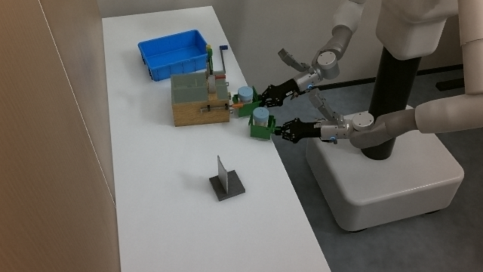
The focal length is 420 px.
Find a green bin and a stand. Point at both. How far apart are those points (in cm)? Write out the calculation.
Green bin: pixel (256, 131), depth ≈ 130.4 cm
Stand: pixel (232, 181), depth ≈ 120.4 cm
Offset in the image plane ≈ 16.3 cm
Depth offset = 130.4 - 120.4 = 10.0 cm
Straight-line distance = sqrt(offset in the image plane^2 + depth offset^2) = sqrt(16.3^2 + 10.0^2) = 19.1 cm
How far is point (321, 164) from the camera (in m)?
1.800
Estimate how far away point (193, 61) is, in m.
1.533
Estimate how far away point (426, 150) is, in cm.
176.2
